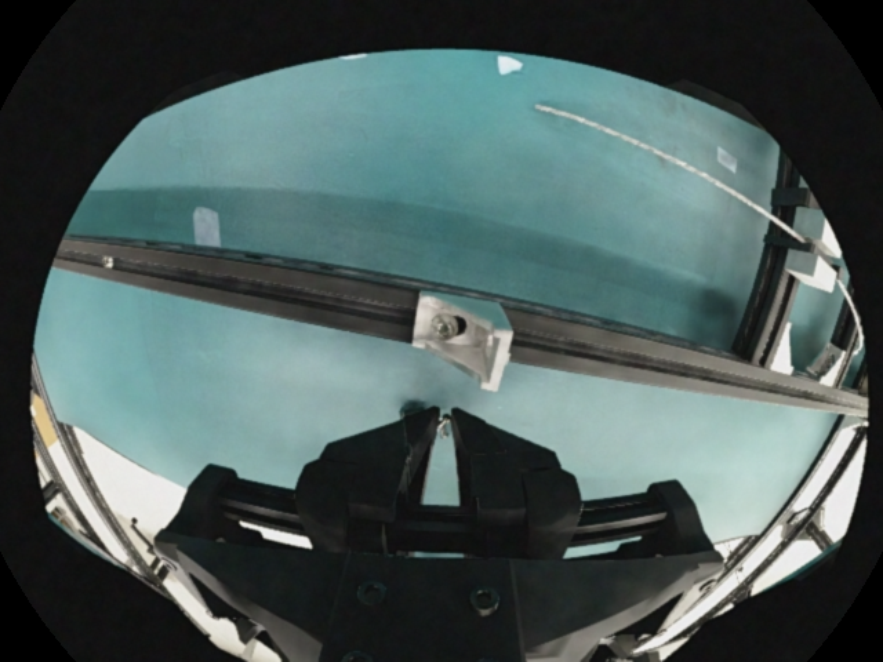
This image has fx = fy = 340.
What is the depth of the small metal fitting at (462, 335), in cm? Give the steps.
Physical size ≈ 2.3 cm
Edge pixels: (457, 368), (469, 298)
Size in pixels = sqrt((469 - 457)^2 + (368 - 298)^2) = 71 px
Distance = focal length * physical size / size in pixels = 340 * 2.3 / 71 = 11.0 cm
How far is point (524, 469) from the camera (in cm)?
8.3
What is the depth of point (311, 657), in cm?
3.5
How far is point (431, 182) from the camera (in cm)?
13.5
